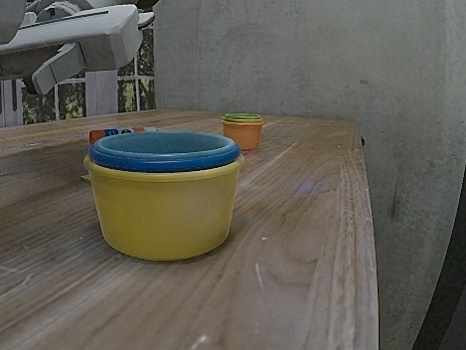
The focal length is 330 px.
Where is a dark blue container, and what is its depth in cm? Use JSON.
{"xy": [222, 160], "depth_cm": 15.1}
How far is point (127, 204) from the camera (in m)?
0.141
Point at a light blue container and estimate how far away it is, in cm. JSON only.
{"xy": [115, 143], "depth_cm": 18.9}
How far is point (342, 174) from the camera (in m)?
0.331
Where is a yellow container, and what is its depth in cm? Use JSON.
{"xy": [190, 214], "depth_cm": 14.6}
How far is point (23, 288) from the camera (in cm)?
11.5
